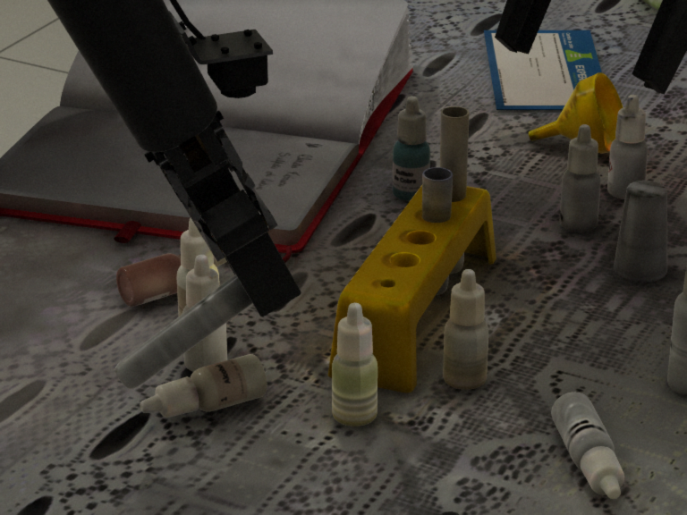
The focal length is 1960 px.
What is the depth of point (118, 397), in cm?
103.8
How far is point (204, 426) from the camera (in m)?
1.01
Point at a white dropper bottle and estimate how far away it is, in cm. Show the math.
Position in the image: (471, 343)
Edges: (443, 354), (487, 355)
Size in pixels = sqrt((487 - 443)**2 + (355 - 354)**2) = 44 px
Real size ~ 2.3 cm
Depth = focal length * real size / size in pixels = 1960 * 2.3 / 44 = 102.5 cm
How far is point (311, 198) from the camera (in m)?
1.21
